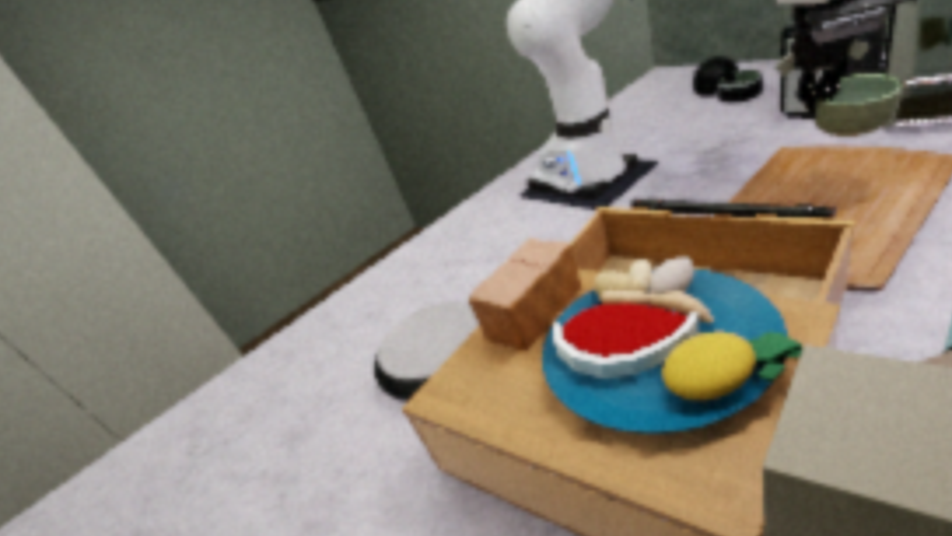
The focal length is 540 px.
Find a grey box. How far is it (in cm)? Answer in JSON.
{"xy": [890, 488], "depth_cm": 28.6}
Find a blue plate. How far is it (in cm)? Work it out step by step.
Location: (656, 408)
Endpoints: (543, 373), (745, 406)
Size in pixels = √((745 − 543)² + (406 − 373)²) = 205 px
Real size ≈ 20.8 cm
Distance = focal length × real size ÷ size in pixels = 540 × 20.8 ÷ 205 = 54.8 cm
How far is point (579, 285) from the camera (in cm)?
72.1
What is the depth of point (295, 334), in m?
1.105
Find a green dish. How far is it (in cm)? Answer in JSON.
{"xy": [859, 110], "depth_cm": 78.5}
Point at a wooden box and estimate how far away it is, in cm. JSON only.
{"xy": [477, 436], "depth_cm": 57.9}
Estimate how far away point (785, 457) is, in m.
0.316
